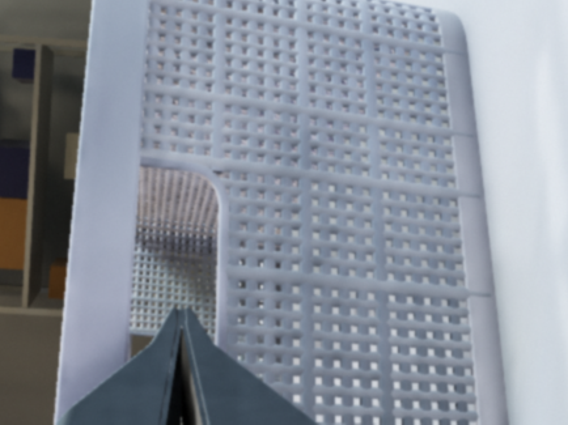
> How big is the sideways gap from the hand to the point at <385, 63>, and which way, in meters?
Should be 0.067 meters to the right.
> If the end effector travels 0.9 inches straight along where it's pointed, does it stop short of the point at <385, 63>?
yes
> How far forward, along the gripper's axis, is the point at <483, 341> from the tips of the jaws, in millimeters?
9 millimeters along the approach axis.
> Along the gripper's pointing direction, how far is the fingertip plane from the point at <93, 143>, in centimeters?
Roughly 2.3 centimeters ahead of the tips.
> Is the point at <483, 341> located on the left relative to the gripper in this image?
no
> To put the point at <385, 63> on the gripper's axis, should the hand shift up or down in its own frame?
It's up.
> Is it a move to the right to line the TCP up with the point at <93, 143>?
no
